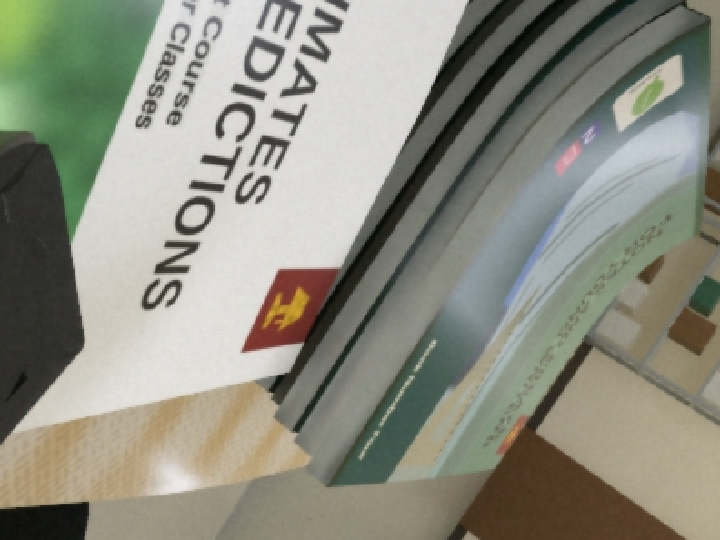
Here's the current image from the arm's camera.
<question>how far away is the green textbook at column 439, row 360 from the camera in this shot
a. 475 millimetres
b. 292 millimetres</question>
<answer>b</answer>
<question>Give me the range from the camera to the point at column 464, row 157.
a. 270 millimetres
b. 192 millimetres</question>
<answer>a</answer>
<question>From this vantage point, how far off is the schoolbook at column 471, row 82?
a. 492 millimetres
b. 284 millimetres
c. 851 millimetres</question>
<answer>b</answer>
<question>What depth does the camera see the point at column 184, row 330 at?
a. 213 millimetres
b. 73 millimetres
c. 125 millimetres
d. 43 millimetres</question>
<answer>a</answer>
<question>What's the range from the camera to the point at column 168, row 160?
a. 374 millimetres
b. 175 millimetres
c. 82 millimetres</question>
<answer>b</answer>
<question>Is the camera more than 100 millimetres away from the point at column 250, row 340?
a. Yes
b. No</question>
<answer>a</answer>
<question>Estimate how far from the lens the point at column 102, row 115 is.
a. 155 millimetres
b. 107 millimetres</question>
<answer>a</answer>
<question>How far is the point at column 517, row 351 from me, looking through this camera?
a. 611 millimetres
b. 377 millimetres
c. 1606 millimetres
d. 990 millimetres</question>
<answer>b</answer>
